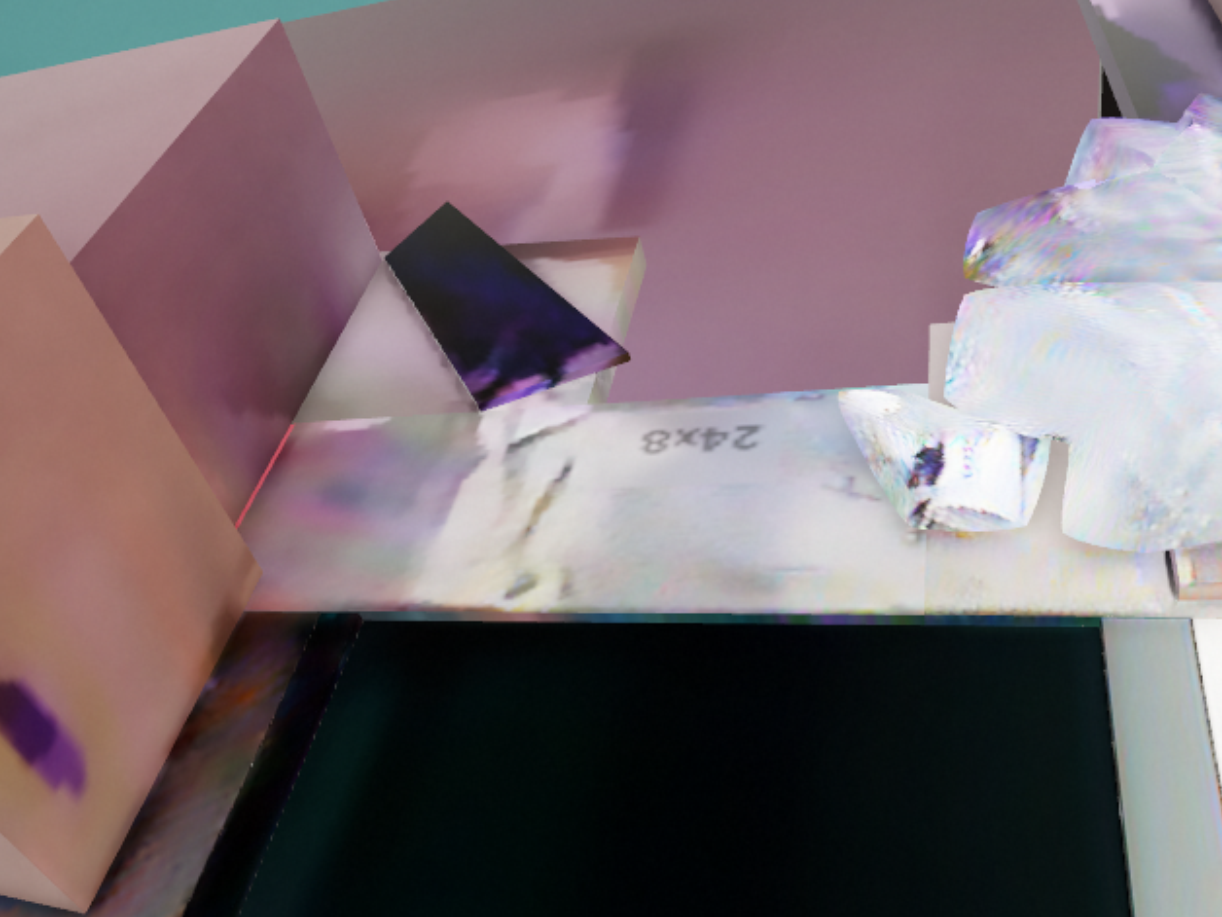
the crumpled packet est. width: 0.114 m
